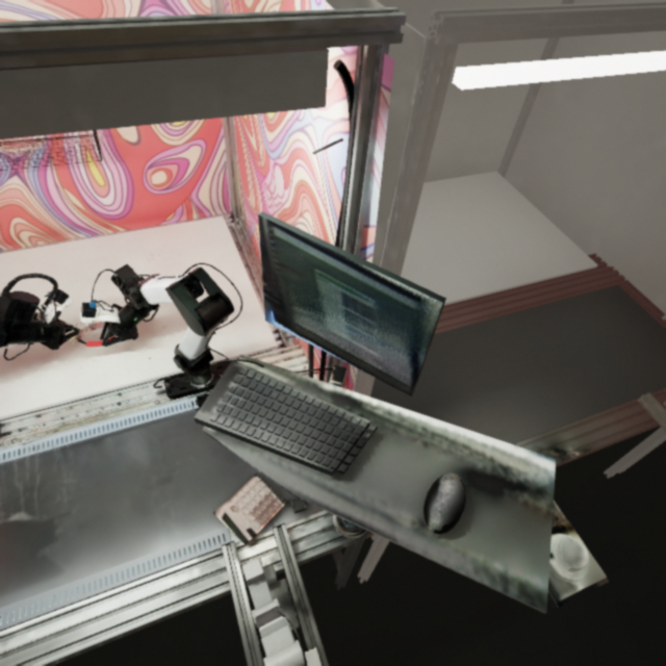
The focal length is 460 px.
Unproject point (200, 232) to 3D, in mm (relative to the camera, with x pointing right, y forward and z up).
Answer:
(-505, 1747, 382)

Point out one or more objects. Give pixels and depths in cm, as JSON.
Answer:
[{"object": "pink calculator", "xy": [254, 507], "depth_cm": 109.0}]

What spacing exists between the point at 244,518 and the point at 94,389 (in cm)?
57.2

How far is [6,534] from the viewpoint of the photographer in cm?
103.0

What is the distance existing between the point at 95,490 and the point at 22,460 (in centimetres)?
21.1

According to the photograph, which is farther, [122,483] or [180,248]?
[180,248]

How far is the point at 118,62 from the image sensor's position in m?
0.463

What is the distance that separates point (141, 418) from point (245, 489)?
0.357 m

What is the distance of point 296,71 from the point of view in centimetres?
53.1

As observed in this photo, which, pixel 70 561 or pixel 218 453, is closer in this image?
pixel 70 561

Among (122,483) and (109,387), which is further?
(109,387)

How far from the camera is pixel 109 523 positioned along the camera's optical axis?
1059 mm

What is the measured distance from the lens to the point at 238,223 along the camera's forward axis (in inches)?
73.92

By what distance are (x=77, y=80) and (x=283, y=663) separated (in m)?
0.756

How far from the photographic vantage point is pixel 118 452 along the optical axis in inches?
46.12

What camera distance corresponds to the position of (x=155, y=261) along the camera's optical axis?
1626 millimetres

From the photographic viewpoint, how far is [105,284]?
1537 mm

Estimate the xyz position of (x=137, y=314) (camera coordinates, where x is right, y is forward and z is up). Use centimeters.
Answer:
(-51.6, 121.5, 4.8)
